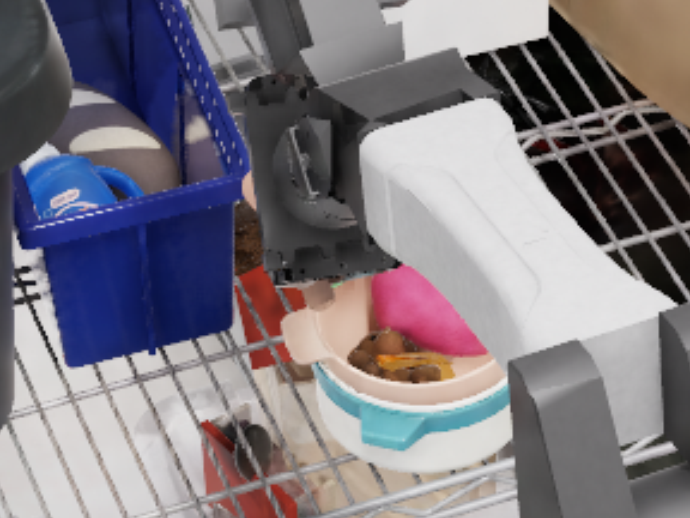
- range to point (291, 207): 1.62 m
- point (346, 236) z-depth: 1.63 m
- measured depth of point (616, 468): 1.28 m
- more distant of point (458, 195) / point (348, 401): point (348, 401)
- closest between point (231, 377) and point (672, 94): point (672, 94)
